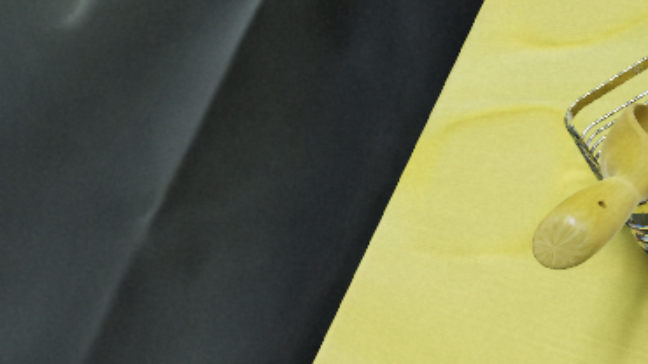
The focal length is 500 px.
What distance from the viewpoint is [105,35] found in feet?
1.82

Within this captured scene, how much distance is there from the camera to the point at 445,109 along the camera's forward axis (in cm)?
59.7

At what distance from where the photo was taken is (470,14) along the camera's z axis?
0.94 meters

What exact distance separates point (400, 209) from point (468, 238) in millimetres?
104

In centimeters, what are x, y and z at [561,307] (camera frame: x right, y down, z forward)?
(19.1, 10.1, 38.7)

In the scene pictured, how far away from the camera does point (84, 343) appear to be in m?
0.49

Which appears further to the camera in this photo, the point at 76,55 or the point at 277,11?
the point at 277,11

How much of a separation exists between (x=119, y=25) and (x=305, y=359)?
0.48 m

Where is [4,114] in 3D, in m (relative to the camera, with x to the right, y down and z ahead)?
(-0.299, -0.061, 0.499)

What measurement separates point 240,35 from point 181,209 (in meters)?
0.22

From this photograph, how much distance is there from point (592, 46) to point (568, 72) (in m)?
0.03

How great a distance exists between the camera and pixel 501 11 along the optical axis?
0.61 metres

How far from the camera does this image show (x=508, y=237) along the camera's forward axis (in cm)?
45.2

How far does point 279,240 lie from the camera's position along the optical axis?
63.4cm

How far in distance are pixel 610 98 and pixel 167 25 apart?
0.46m

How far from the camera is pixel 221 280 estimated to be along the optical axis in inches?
23.49

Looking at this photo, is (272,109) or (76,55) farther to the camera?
(272,109)

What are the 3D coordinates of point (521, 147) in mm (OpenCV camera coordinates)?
(195, -33, 493)

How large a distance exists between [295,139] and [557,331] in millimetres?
383

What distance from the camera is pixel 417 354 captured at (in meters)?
0.46

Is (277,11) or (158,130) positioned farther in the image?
(277,11)
